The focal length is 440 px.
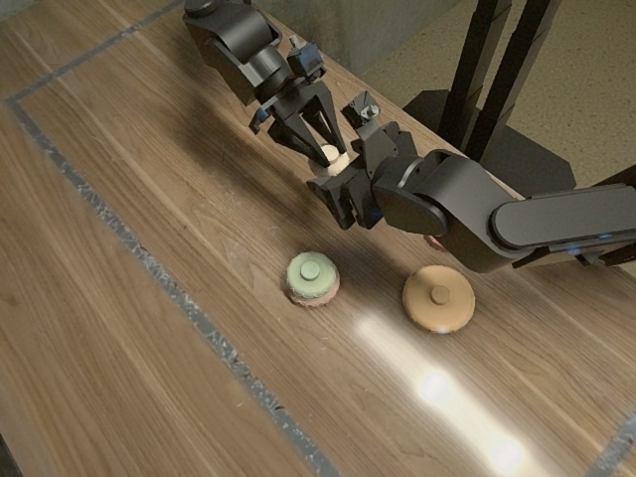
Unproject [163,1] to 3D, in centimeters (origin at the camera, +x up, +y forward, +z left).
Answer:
(48.9, 91.6, 31.9)

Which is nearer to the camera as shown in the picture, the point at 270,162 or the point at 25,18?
the point at 270,162

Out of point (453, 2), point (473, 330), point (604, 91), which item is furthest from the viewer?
point (453, 2)

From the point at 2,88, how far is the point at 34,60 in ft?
0.272

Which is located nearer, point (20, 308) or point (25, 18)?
point (20, 308)

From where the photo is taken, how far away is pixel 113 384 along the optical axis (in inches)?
22.45

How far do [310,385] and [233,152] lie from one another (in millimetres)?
391

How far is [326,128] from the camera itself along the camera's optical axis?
566 millimetres

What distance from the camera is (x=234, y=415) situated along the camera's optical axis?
1.790 feet

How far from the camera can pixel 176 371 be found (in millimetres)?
574

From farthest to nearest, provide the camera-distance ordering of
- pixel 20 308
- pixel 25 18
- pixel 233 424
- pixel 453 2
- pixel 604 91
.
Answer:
pixel 453 2 → pixel 604 91 → pixel 25 18 → pixel 20 308 → pixel 233 424

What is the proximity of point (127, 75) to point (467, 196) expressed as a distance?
0.699 meters

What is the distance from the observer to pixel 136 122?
769 millimetres

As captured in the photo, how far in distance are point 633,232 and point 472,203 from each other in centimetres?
15.0

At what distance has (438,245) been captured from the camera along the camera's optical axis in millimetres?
624

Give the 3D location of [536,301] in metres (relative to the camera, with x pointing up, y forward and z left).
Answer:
(-0.084, 0.592, -0.291)

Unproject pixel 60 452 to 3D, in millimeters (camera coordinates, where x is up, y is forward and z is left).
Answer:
(-259, 536, 312)

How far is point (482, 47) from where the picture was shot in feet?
3.163

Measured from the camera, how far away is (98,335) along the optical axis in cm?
60.0

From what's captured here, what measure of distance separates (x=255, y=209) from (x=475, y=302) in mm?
343

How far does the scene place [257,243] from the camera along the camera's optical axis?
65.1 cm

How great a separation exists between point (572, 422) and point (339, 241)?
1.197 ft

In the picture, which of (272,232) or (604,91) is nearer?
(272,232)
